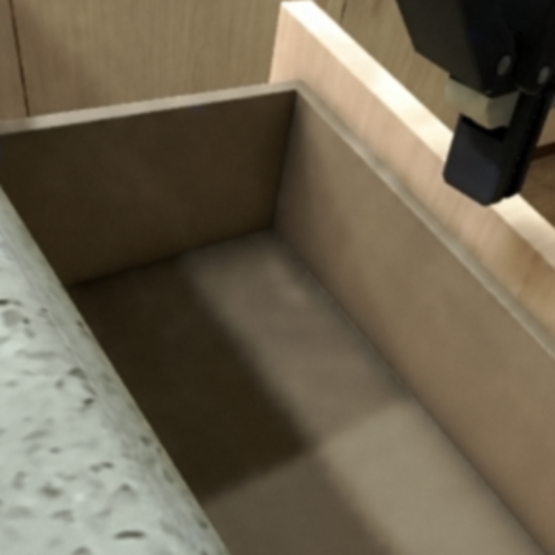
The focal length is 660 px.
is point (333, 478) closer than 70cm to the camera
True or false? True.
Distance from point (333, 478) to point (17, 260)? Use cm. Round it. Approximately 18cm.
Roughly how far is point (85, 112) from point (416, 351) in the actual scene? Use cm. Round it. Approximately 17cm.
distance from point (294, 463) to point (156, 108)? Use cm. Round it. Approximately 16cm.
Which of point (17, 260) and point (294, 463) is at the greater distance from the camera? Point (294, 463).
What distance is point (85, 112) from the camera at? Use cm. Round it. Approximately 29cm.
